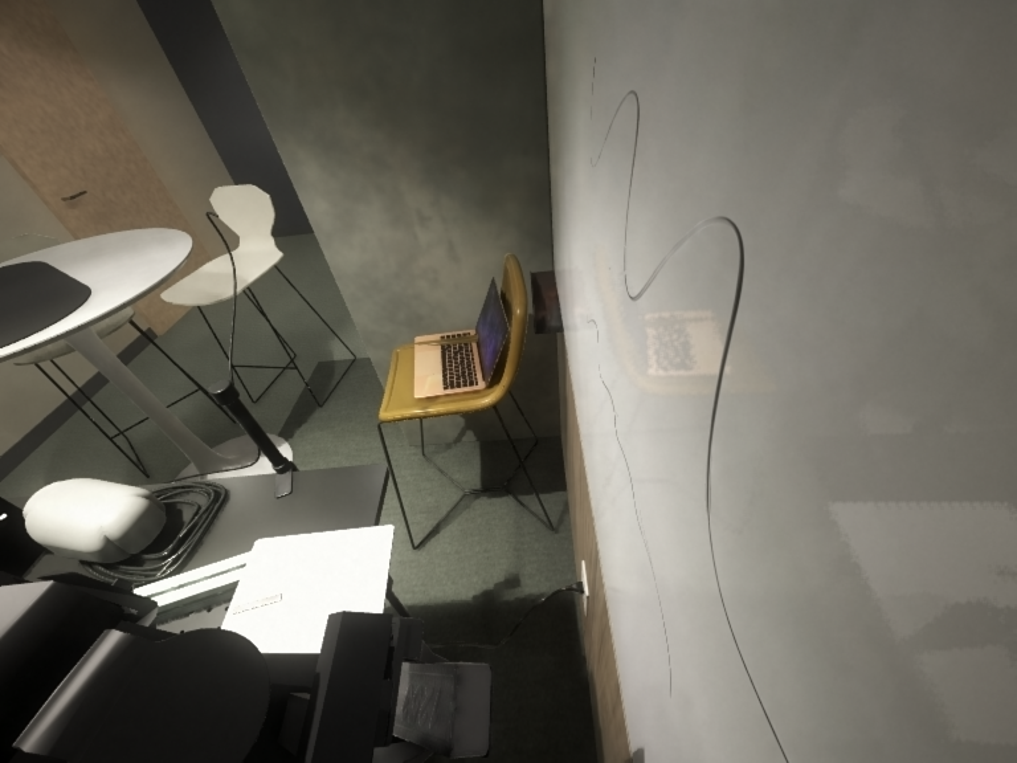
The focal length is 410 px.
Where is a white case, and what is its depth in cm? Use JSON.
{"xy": [118, 519], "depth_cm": 60.3}
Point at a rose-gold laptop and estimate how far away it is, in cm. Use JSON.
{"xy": [446, 364], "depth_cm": 125.1}
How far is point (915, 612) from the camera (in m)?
0.078
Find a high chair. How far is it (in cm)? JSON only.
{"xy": [242, 284], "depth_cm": 181.0}
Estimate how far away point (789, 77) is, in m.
0.102
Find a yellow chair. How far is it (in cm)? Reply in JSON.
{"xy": [517, 300], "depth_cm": 100.9}
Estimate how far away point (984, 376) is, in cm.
6.2
